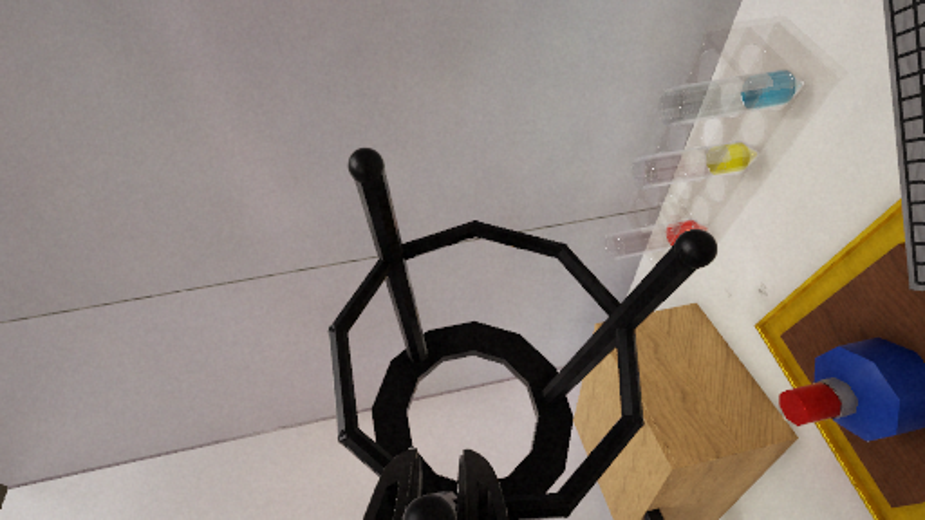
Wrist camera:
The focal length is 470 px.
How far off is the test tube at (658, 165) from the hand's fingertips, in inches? 14.6 inches.
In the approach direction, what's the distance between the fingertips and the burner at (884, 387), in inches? 6.3 inches.
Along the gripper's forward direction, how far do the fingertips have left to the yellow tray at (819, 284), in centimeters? 26.5 centimeters.
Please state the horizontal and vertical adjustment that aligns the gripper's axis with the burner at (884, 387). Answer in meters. Right 0.290 meters and down 0.119 meters.
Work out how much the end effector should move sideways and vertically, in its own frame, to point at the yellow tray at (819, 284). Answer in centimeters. Right 30.9 centimeters and down 10.0 centimeters.
